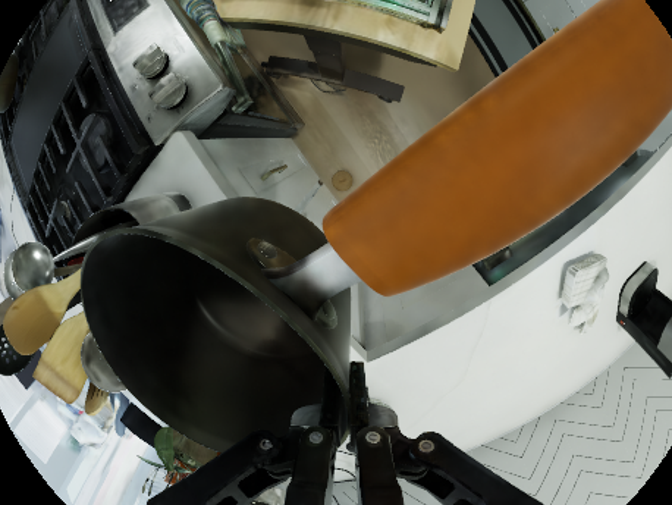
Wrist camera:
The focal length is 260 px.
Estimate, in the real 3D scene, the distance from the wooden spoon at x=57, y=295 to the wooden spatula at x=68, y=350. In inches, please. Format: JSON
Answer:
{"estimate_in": 2.4}
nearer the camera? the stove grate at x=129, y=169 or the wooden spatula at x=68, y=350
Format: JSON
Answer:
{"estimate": "wooden spatula"}
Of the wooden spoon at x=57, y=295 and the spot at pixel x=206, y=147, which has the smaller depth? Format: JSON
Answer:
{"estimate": "wooden spoon at x=57, y=295"}
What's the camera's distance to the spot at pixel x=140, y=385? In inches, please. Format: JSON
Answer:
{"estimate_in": 5.5}
